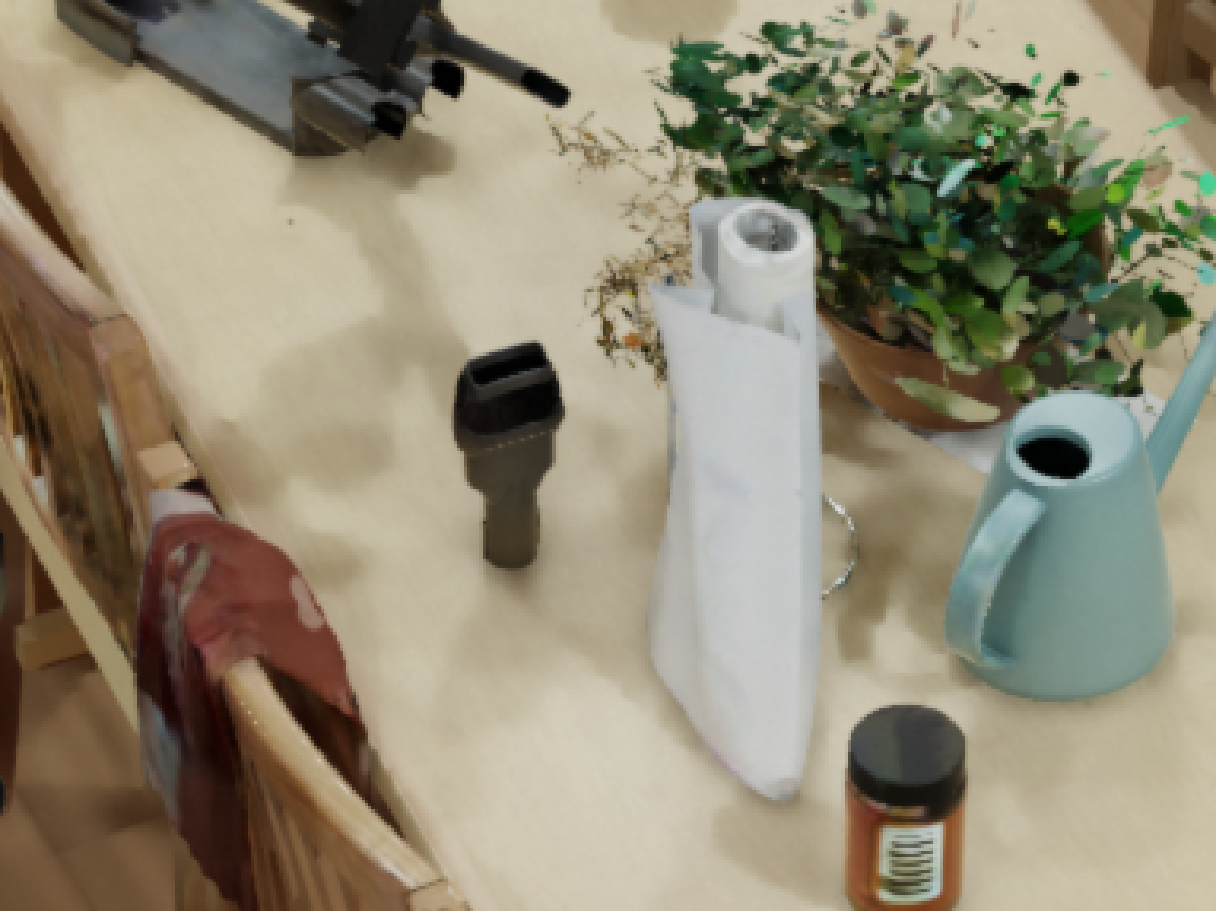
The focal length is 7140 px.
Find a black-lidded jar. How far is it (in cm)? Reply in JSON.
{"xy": [915, 890], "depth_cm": 437.7}
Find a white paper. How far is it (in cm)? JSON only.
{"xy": [738, 557], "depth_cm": 446.8}
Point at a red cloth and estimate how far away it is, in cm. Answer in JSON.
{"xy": [255, 591], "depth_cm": 444.9}
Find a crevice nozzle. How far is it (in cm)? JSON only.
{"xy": [484, 58], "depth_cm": 474.7}
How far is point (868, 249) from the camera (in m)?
4.723
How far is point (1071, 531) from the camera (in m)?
4.486
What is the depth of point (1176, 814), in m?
4.482
